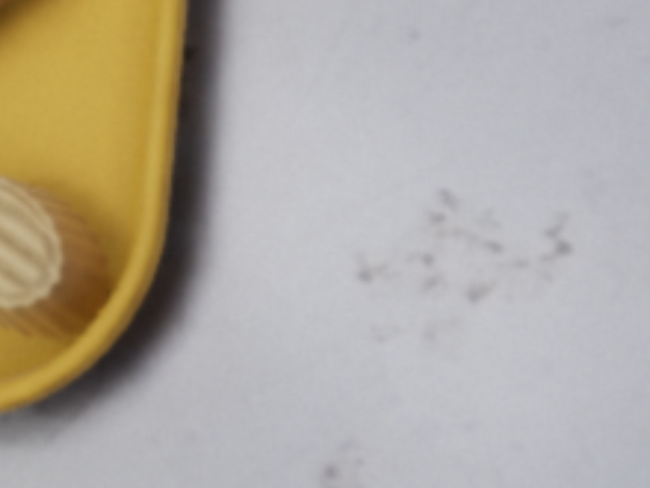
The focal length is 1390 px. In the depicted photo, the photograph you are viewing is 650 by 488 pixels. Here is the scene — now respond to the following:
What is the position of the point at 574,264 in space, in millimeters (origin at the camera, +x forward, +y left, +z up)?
(235, -43, -4)

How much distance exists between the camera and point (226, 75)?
10.36 inches

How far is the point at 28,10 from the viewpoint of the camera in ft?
0.903

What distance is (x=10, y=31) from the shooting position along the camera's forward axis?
27.5 centimetres

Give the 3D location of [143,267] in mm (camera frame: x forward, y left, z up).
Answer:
(240, 31, -4)

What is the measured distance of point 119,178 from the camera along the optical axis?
260mm

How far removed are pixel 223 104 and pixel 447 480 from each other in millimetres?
82

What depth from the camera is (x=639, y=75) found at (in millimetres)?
240

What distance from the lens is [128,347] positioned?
0.837ft

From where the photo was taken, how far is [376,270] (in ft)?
0.805

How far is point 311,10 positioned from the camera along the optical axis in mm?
261

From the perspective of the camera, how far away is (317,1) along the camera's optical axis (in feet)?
0.858

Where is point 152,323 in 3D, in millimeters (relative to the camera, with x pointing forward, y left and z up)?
(255, 31, -14)
